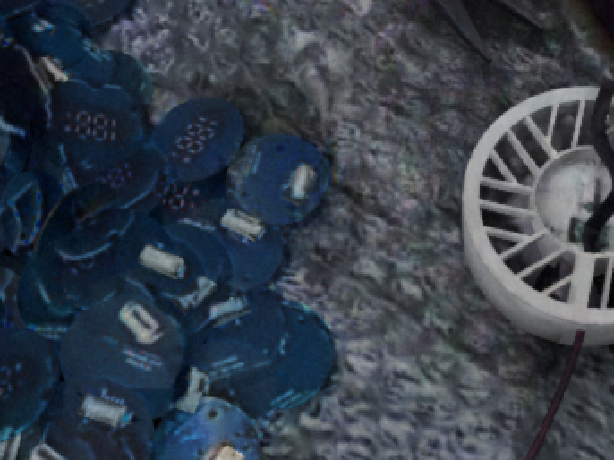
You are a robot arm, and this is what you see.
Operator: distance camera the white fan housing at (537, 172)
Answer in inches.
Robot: 10.0
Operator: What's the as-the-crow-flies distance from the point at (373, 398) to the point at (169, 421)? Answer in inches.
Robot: 2.3
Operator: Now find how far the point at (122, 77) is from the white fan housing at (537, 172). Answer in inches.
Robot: 5.8
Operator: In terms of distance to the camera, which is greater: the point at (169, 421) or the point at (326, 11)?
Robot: point at (326, 11)
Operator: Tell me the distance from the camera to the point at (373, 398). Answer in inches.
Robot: 10.4
